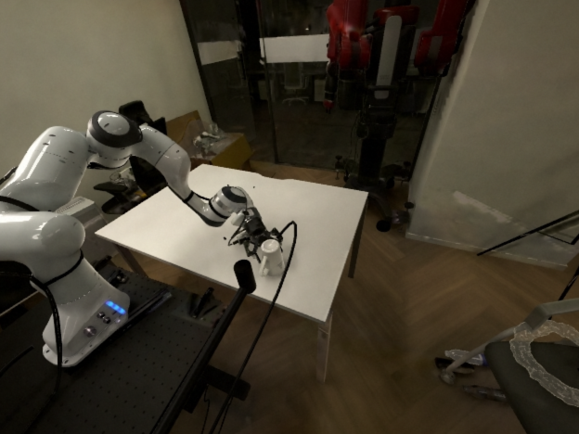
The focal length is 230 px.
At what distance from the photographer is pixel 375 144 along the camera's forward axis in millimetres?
1895

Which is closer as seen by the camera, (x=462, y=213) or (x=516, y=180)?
(x=516, y=180)

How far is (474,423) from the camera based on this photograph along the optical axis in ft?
3.418

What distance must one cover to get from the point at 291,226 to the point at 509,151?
1374 millimetres

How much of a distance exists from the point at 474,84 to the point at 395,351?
5.022 ft

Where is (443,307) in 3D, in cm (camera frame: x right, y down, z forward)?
(99.8, 58.7, 147.5)

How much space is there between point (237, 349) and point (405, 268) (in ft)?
4.291

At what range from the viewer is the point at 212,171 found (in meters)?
1.610

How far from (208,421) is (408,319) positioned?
124.3cm

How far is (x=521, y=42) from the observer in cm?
107.5

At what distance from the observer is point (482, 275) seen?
1632mm

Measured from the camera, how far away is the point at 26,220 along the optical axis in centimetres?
47.7

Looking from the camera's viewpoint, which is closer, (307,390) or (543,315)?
(543,315)

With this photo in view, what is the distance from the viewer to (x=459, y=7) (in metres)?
1.273

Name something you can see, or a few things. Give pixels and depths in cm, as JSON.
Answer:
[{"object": "white cup", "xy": [269, 267], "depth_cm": 85.0}, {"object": "gray chair", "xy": [523, 398], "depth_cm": 77.3}, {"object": "dark bottle", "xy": [486, 395], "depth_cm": 107.9}, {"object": "translucent curved packaging", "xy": [534, 370], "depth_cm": 78.4}]

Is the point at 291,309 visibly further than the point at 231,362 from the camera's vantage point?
No

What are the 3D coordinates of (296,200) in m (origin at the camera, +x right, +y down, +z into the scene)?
(0.040, -0.089, 1.264)

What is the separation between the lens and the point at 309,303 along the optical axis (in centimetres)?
78.1
